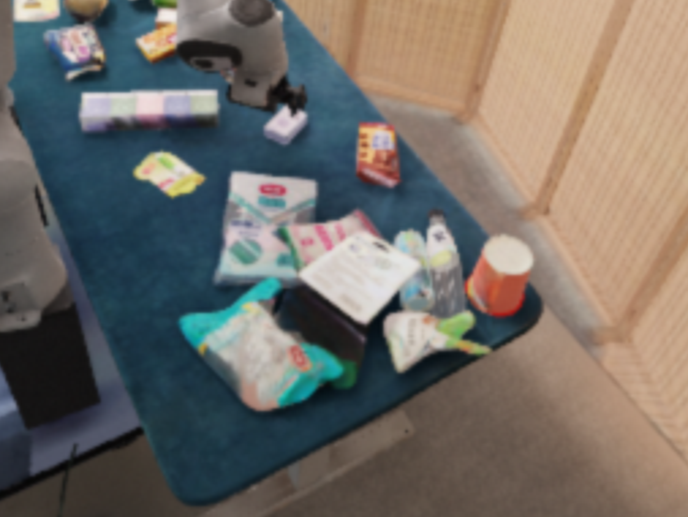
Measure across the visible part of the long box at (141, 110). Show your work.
True span ≈ 27.8 cm
Opposite edges: (79, 112), (217, 108)
Span in the image = √((217 - 79)² + (112 - 108)²) = 138 px
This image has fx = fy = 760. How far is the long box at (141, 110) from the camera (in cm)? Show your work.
Depth = focal length · true span / span in the image = 760 · 27.8 / 138 = 153.1 cm
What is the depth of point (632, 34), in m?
2.017
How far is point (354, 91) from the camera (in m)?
1.766
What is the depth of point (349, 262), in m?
1.331
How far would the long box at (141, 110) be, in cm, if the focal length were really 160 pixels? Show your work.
Depth = focal length · true span / span in the image = 160 · 27.8 / 138 = 32.2 cm
